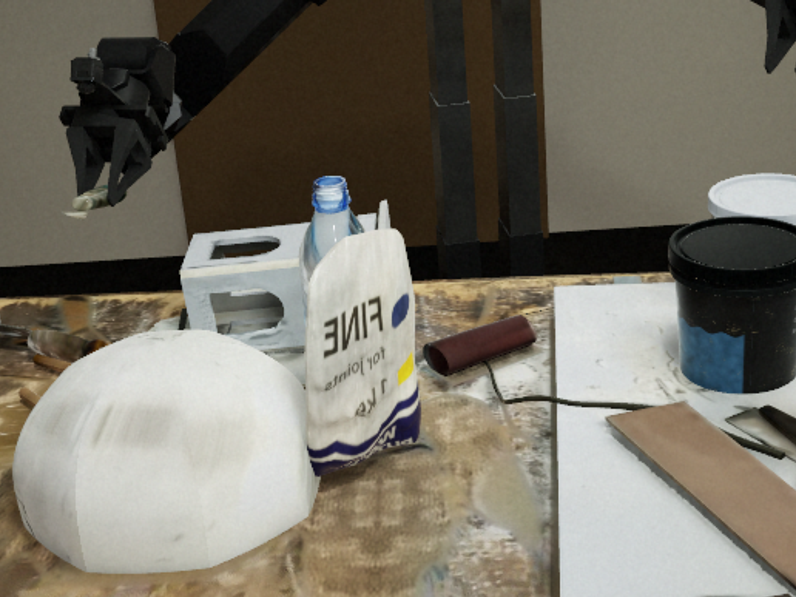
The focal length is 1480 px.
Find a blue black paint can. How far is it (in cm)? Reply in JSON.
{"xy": [711, 321], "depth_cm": 125.8}
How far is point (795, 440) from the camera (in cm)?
118.9
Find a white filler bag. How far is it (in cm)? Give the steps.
Pixel: (361, 272)
Edge pixels: (359, 234), (364, 460)
Size in pixels = sqrt((364 - 359)^2 + (460 - 234)^2) = 226 px
Physical size: about 19.4 cm
Distance = focal length * physical size / size in pixels = 1480 * 19.4 / 226 = 127.0 cm
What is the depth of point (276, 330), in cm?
147.3
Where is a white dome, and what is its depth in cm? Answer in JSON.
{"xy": [144, 452], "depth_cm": 113.6}
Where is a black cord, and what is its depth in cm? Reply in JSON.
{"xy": [603, 404], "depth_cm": 127.3}
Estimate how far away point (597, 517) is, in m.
1.120
